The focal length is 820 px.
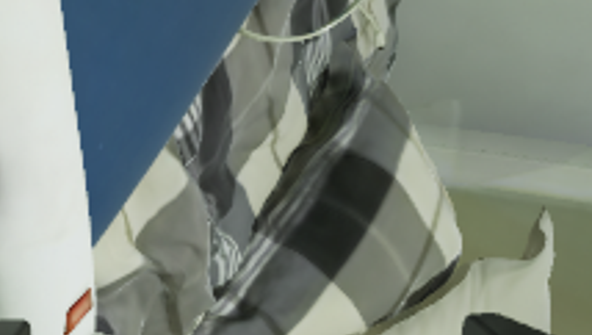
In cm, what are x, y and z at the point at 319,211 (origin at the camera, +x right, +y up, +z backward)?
(2.2, -4.5, -83.0)

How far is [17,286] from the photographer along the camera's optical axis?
0.15m

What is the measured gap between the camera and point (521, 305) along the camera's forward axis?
0.98 meters

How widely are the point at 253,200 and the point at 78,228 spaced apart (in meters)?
0.65

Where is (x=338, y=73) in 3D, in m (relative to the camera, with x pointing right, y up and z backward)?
(0.047, 0.108, -0.965)

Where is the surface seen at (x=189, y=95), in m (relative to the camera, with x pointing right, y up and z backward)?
(-0.068, 0.046, -0.522)

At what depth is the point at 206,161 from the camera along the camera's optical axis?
67.3 cm

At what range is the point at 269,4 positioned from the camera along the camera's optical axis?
28.74 inches

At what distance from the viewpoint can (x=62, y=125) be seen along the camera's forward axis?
0.15 m

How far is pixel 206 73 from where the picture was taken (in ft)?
1.79

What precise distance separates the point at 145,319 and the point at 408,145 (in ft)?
1.44

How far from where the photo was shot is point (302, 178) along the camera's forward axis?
87.0 cm

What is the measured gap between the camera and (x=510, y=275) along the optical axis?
3.169ft

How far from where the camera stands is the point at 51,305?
158mm
